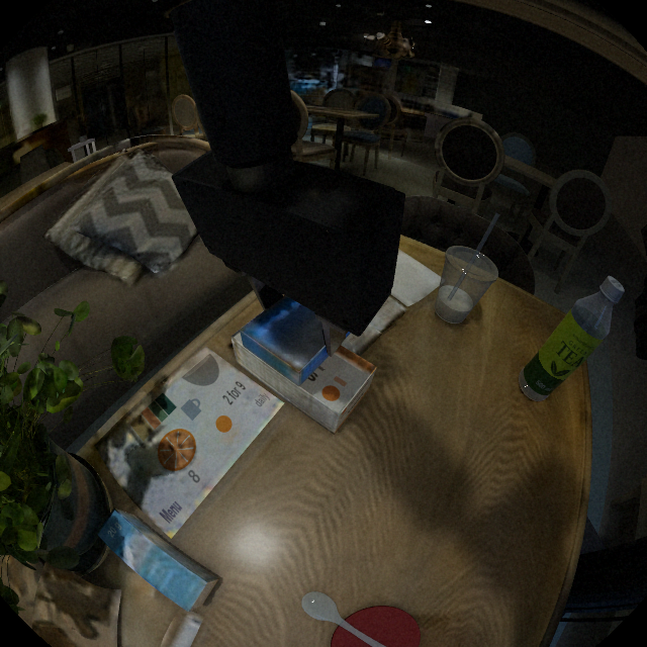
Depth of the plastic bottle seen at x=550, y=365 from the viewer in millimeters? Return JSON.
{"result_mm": 309}
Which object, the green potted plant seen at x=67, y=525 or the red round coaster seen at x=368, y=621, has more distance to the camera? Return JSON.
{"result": "red round coaster"}
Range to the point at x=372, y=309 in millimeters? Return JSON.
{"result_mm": 178}
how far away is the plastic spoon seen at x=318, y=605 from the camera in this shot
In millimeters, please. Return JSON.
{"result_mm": 178}
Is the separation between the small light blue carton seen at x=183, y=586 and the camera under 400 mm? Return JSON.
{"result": true}
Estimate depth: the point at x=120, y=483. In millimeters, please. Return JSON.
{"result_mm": 238}
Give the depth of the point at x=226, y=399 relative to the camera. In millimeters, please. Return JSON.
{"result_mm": 333}
